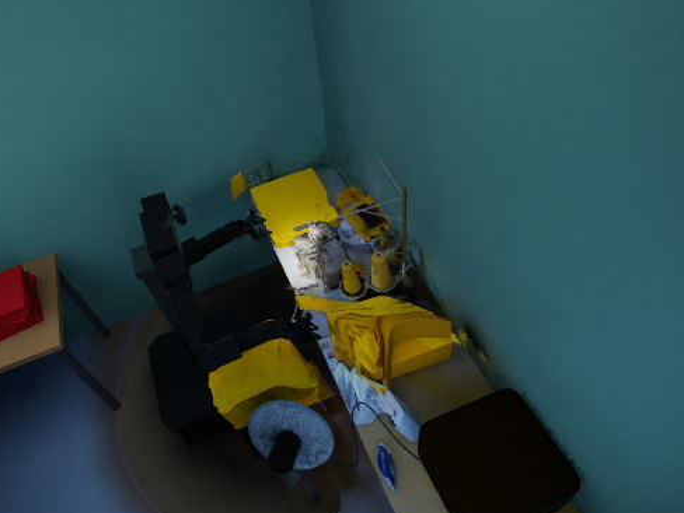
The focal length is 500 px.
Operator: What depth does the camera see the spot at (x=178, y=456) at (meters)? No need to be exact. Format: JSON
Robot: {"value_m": 2.6}
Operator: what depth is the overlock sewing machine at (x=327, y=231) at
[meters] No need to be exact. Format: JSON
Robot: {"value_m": 2.3}
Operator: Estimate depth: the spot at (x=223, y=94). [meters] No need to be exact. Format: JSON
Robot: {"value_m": 2.5}
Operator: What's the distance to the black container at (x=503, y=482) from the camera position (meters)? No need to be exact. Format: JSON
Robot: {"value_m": 1.5}
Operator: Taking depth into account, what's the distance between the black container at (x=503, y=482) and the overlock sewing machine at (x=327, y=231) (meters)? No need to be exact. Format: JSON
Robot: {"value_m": 1.3}
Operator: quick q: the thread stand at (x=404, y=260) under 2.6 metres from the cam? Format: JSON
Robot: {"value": true}
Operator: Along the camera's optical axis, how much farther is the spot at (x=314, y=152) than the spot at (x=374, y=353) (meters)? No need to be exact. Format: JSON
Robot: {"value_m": 1.1}
